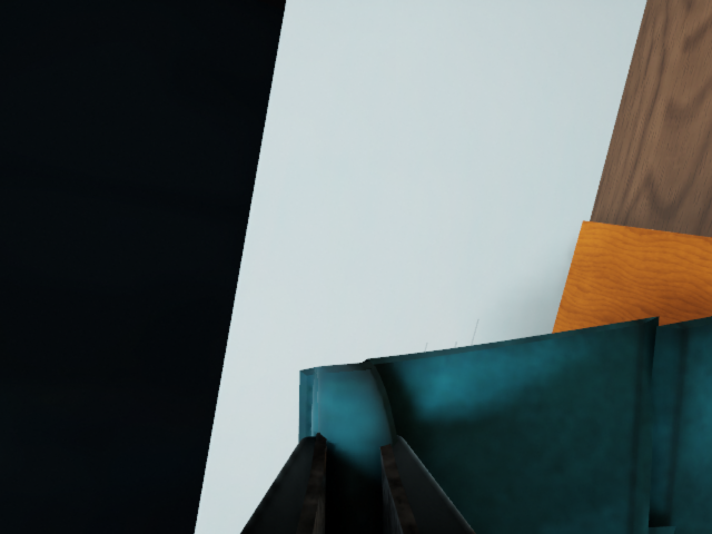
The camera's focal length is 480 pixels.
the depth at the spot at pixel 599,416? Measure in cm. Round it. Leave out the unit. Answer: 10
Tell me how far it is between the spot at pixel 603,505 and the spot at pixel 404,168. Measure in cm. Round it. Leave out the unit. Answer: 38
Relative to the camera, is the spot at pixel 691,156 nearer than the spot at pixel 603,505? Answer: no
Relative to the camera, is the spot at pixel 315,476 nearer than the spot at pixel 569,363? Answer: yes
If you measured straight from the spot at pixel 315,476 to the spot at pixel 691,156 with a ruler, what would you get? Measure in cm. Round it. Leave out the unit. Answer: 52
